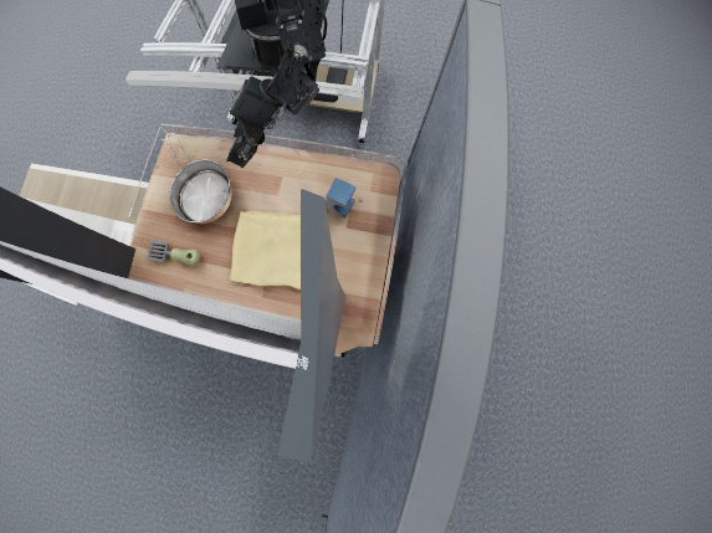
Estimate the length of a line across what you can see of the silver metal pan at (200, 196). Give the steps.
Physical size ≈ 8.6 cm
Edge pixels: (173, 178), (228, 176)
Apparent size = sqrt((228 - 173)^2 + (178 - 176)^2) = 55 px
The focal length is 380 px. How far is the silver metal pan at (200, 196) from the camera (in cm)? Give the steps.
Distance = focal length * physical size / apparent size = 380 * 8.6 / 55 = 59.4 cm
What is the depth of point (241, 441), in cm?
101.0
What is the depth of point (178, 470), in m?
0.99
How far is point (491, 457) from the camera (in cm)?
95.4
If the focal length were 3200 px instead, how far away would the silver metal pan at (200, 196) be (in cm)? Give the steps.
Distance = focal length * physical size / apparent size = 3200 * 8.6 / 55 = 500.4 cm
